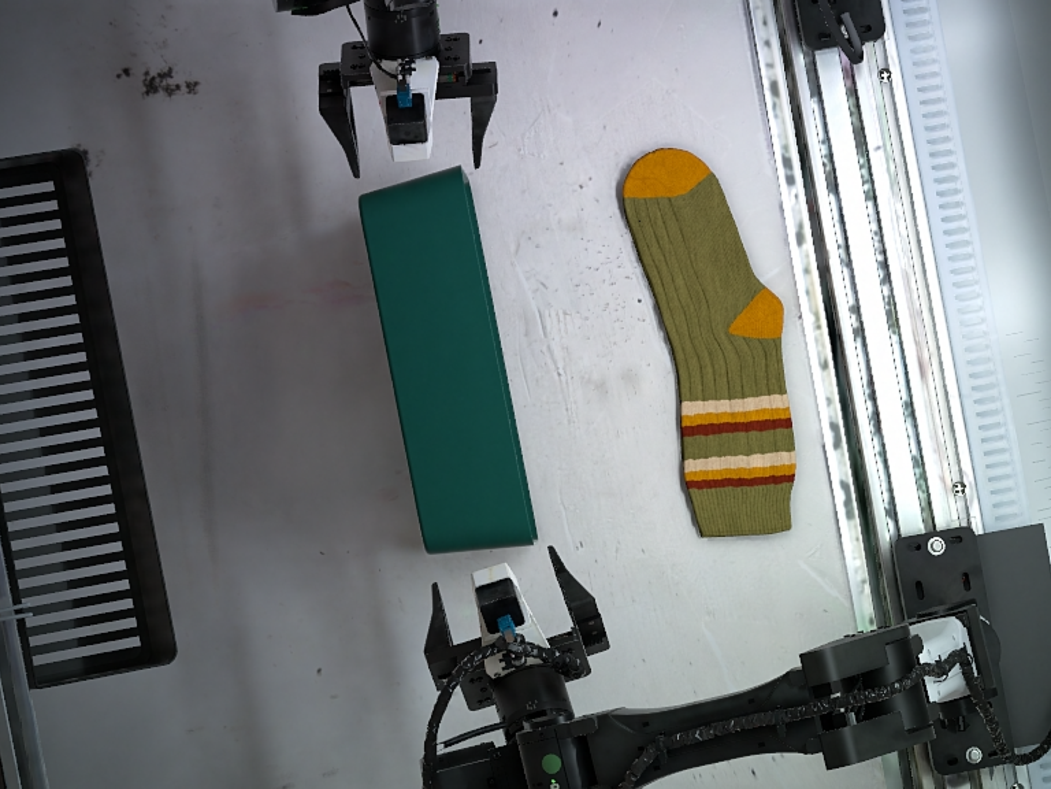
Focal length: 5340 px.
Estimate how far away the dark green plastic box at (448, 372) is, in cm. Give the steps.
Real span: about 29.7 cm
Edges: (411, 179), (482, 550)
Apparent span = sqrt((482 - 411)^2 + (550 - 179)^2) = 378 px
Depth = focal length * real span / apparent span = 5340 * 29.7 / 378 = 419.6 cm
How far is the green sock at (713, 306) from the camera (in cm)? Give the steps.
Real span: about 32.7 cm
Edges: (679, 149), (764, 534)
Apparent span = sqrt((764 - 679)^2 + (534 - 149)^2) = 394 px
Depth = focal length * real span / apparent span = 5340 * 32.7 / 394 = 443.2 cm
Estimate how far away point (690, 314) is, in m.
4.431
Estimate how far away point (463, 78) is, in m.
4.172
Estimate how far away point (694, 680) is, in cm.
443.0
